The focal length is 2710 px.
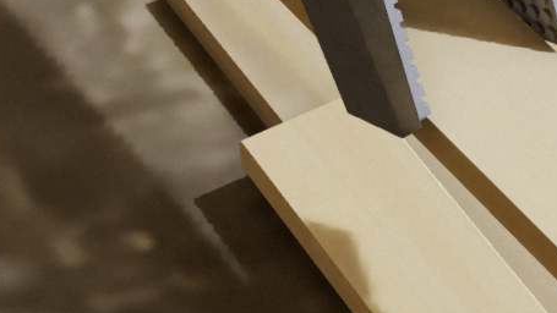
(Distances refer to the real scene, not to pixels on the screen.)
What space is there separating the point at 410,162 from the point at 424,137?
83mm

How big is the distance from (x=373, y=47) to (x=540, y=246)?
51 millimetres

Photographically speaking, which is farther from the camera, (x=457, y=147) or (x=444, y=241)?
(x=444, y=241)

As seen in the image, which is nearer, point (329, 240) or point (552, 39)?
point (552, 39)

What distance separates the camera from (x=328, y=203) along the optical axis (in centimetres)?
62.5

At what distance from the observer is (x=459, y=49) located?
557 millimetres

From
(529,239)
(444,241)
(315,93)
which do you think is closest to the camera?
(529,239)

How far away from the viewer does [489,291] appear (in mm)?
603

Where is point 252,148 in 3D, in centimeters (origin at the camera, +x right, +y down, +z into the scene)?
(-0.6, -0.2, 63.8)

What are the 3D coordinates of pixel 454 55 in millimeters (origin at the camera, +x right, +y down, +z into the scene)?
(36, -21, 556)

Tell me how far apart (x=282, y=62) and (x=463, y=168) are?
0.457 ft

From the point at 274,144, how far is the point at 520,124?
109mm

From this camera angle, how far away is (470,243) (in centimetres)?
61.3

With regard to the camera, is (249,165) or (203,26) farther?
(203,26)

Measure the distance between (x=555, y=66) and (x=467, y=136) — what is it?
0.087ft

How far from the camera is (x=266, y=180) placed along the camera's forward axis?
2.077 feet

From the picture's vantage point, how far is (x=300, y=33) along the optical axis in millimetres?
678

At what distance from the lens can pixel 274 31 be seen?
2.229ft

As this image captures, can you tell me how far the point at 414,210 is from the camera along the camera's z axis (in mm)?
621

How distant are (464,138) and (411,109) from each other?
0.040 ft

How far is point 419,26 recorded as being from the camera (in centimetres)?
56.3

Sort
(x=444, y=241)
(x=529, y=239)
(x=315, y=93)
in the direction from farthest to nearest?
(x=315, y=93) → (x=444, y=241) → (x=529, y=239)

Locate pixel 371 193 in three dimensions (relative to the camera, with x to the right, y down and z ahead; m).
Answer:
(0.021, 0.009, 0.626)
